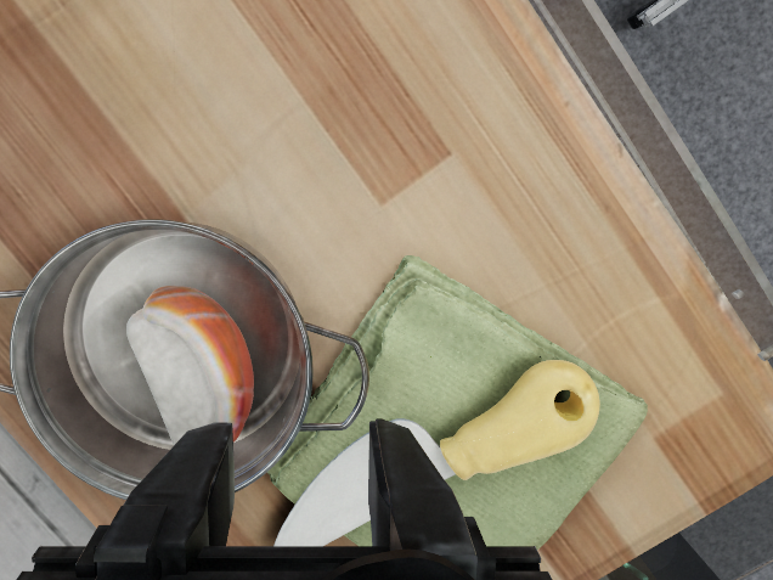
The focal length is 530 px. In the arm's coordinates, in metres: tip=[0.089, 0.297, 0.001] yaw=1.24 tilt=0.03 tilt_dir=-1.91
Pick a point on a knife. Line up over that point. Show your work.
Knife: at (497, 437)
Where the gripper would land: (304, 406)
Error right in the picture: about 0.066 m
Error up in the picture: about -0.016 m
Picture right, in the arm's axes = (cos(yaw), sin(yaw)) = (cos(1.24), sin(1.24)) = (0.325, 0.946)
Picture up, in the arm's axes = (-sin(yaw), cos(yaw)) = (-0.946, 0.325)
Move = error right * picture right + error up * picture up = 0.066 * (0.325, 0.946) + (-0.016) * (-0.946, 0.325) = (0.037, 0.057) m
Target = tip + move = (0.089, 0.297) + (0.037, 0.057) = (0.126, 0.354) m
Length of the move = sqrt(0.037^2 + 0.057^2) = 0.068 m
Already lined up (within 0.02 m)? 0.068 >= 0.02, so no
